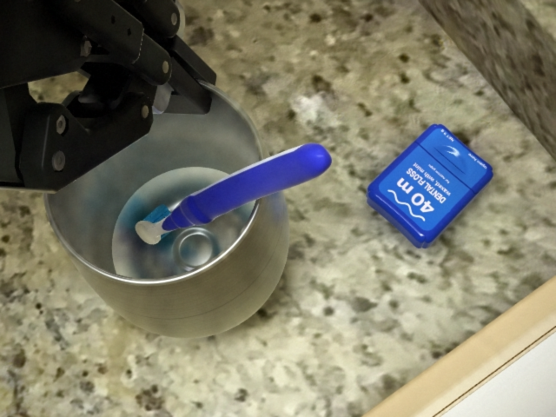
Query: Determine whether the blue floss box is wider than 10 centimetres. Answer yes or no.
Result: No.
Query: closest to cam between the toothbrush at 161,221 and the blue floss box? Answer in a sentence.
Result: The toothbrush is closest.
